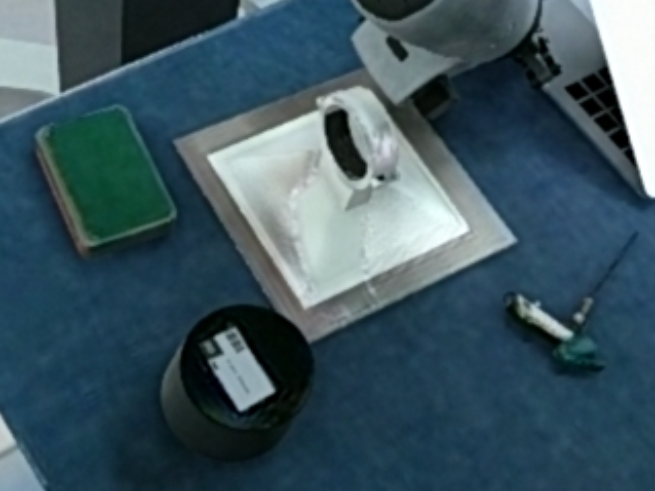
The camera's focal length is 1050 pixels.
Is the black cylinder's width under 17 centimeters? Yes or no?
Answer: yes
Using depth, how far is the square plate at (341,181) from the black cylinder at (220,397) in centimetres?
Answer: 20.6 centimeters
Which is farther away in this picture, the black cylinder or the square plate?
Answer: the square plate
